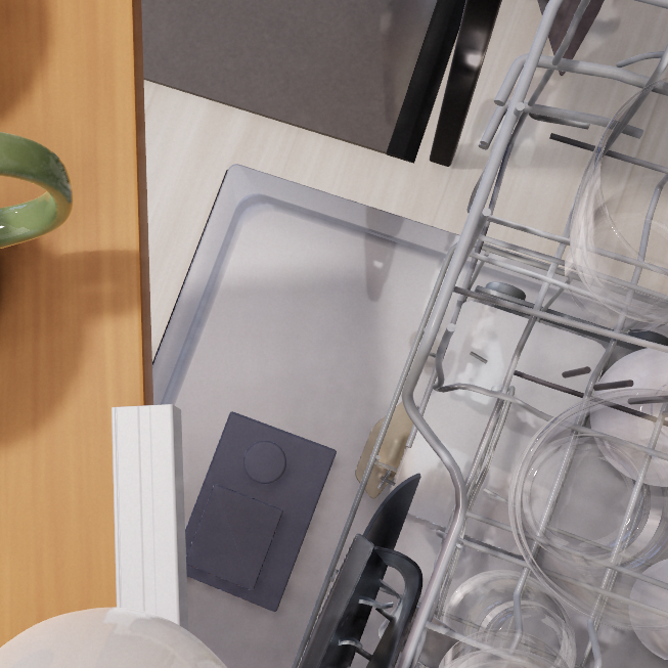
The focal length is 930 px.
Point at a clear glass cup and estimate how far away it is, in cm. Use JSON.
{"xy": [633, 550], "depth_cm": 43.6}
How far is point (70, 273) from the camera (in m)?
0.342
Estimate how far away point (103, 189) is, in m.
0.343
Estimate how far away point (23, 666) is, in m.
0.165
